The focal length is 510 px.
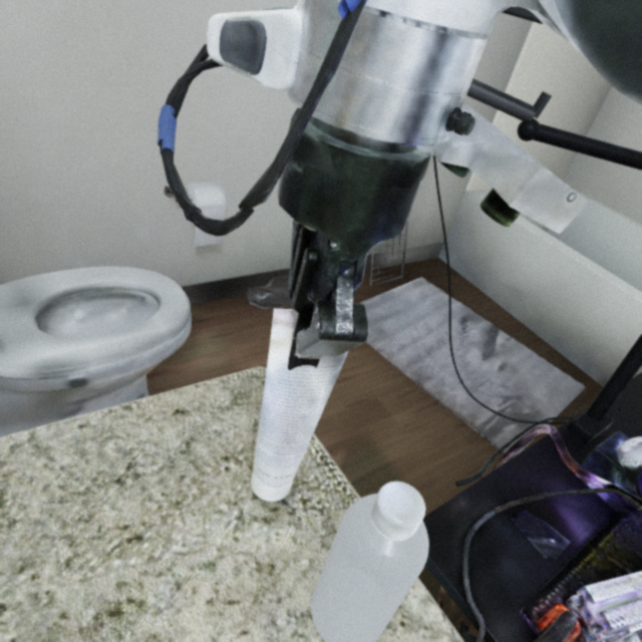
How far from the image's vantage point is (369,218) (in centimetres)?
25.2

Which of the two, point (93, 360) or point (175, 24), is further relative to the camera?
point (175, 24)

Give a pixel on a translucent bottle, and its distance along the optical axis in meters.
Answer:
(350, 612), 0.329 meters

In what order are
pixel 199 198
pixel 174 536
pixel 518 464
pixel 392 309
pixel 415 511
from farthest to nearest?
1. pixel 392 309
2. pixel 199 198
3. pixel 518 464
4. pixel 174 536
5. pixel 415 511

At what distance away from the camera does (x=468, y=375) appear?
197.8cm

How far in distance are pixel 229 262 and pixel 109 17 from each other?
0.894 m

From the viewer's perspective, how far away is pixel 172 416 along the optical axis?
0.503 metres

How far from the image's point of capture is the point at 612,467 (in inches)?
25.96

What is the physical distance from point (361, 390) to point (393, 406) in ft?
0.413

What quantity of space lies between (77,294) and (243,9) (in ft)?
3.013

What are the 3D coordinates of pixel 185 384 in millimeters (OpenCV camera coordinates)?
(-447, 210, 1662)

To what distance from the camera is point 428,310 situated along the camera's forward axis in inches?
89.72

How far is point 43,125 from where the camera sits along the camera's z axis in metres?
1.339

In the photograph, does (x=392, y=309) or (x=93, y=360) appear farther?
(x=392, y=309)

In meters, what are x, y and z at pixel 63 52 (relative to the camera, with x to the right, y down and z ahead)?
(-0.644, -0.671, 1.264)

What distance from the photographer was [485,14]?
20.3 centimetres

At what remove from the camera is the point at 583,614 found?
51.7 centimetres

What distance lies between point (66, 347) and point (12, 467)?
75.7 cm
